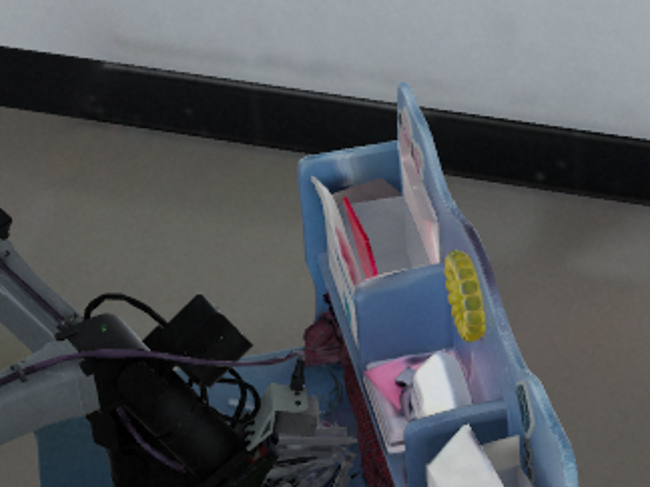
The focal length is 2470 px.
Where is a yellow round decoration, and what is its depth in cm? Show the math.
Location: (464, 315)
Opposite edges: (455, 250), (473, 340)
Apparent size = sqrt((473 - 455)^2 + (340 - 250)^2) = 92 px
True size ≈ 9.3 cm
Distance = focal length * true size / apparent size = 2470 * 9.3 / 92 = 249.7 cm
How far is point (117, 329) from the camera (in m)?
2.264
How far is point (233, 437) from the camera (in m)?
2.337
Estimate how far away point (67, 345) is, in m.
2.251
